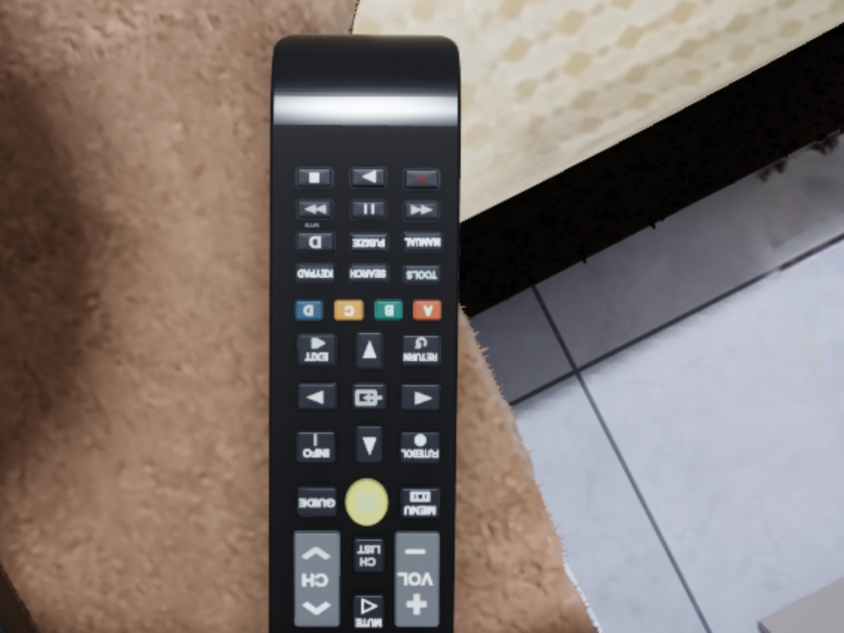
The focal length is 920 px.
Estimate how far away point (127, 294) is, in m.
0.243
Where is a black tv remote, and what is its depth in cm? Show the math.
Location: (381, 312)
Edges: (269, 441), (456, 441)
Span in the image = 456 - 269 = 187 px
Physical span: about 4.6 cm
Depth = focal length * physical span / span in the image = 920 * 4.6 / 187 = 22.6 cm
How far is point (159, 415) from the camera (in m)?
0.245
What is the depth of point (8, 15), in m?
0.240
